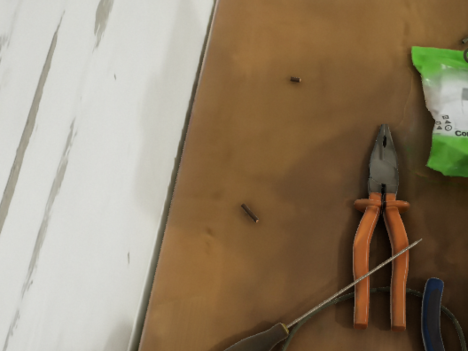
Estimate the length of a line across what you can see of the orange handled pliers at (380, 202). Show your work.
Physical size ≈ 5.1 cm
Opposite edges: (354, 201), (410, 204)
Size in pixels = sqrt((410 - 354)^2 + (204 - 201)^2) = 56 px
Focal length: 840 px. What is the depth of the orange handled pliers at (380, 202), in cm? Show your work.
Depth = focal length * physical size / size in pixels = 840 * 5.1 / 56 = 76.5 cm
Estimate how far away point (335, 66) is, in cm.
85.5
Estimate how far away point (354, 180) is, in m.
0.808
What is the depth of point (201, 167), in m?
0.830
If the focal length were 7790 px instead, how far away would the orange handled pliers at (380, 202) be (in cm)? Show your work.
Depth = focal length * physical size / size in pixels = 7790 * 5.1 / 56 = 709.4 cm
